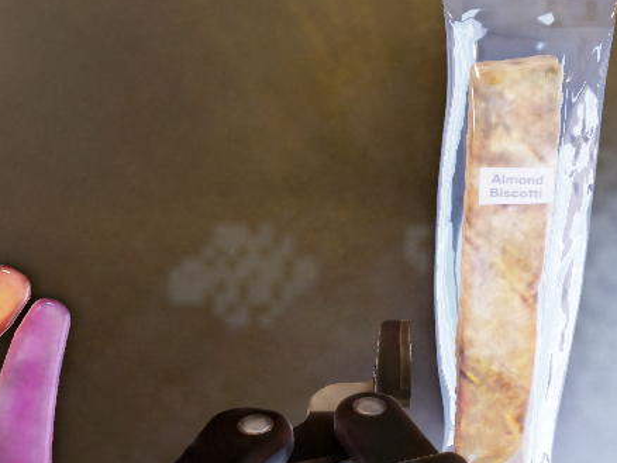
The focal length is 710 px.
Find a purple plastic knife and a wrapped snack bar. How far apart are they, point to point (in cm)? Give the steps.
Purple plastic knife: at (47, 321), depth: about 22.7 cm
Wrapped snack bar: at (510, 44), depth: about 18.5 cm
Offset in the image plane: about 16.1 cm
Depth offset = 22.7 - 18.5 = 4.2 cm
Straight-line distance = sqrt(offset in the image plane^2 + depth offset^2) = sqrt(16.1^2 + 4.2^2) = 16.6 cm
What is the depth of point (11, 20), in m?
0.199
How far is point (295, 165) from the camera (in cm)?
21.3
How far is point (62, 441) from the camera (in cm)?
24.6
